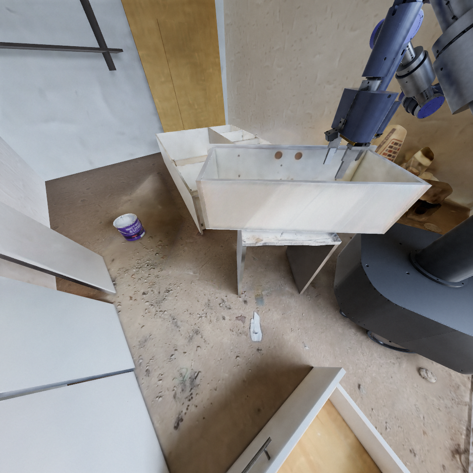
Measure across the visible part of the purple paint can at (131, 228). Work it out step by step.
True span ≈ 24.7 cm
Opposite edges: (121, 215), (139, 238)
Span in the image = √((139 - 121)² + (238 - 215)²) = 29 px
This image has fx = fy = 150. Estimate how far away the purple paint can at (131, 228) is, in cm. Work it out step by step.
Distance from the camera = focal length × true span / span in the image = 150 × 24.7 / 29 = 127.8 cm
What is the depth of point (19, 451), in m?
0.349
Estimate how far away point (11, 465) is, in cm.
33.0
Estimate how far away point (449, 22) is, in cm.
24.1
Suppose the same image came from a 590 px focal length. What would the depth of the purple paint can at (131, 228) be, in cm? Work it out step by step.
Distance from the camera = focal length × true span / span in the image = 590 × 24.7 / 29 = 502.5 cm
